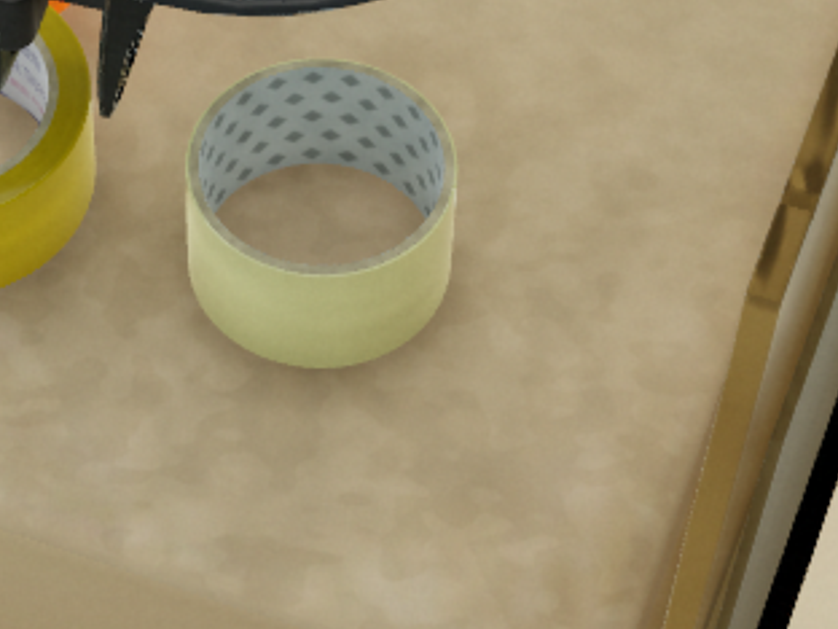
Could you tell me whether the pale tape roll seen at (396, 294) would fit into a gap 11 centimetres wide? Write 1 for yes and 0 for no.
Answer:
1
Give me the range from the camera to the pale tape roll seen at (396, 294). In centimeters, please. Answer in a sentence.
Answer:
That's 105.2 centimetres.
